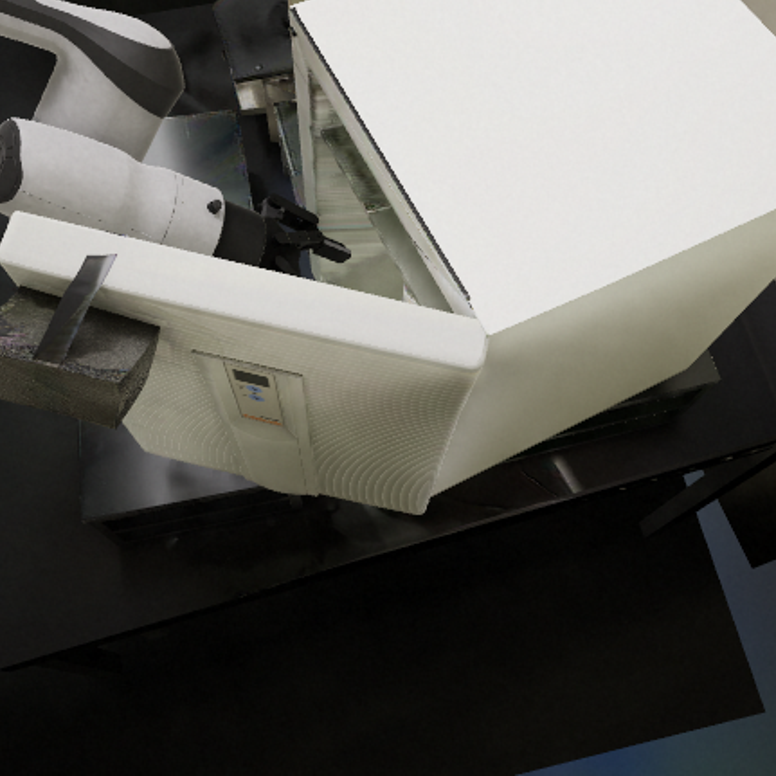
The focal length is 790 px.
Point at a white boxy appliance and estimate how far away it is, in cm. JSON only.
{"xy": [580, 65], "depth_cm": 65.3}
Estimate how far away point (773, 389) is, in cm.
130.4
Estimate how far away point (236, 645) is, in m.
1.707
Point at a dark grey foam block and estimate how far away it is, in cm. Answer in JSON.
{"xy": [90, 377], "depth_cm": 53.1}
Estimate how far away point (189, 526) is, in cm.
108.1
